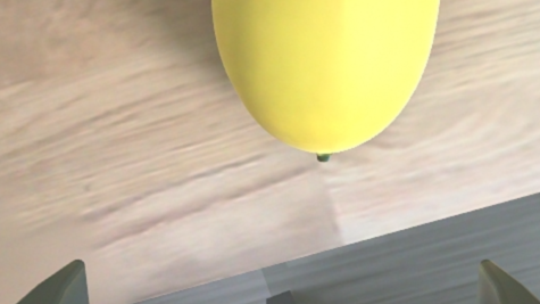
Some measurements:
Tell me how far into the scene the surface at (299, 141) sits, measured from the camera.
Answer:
24.3 cm
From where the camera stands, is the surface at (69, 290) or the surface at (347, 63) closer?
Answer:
the surface at (69, 290)
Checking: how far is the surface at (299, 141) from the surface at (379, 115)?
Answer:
2.5 cm
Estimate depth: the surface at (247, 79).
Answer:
23.1 cm
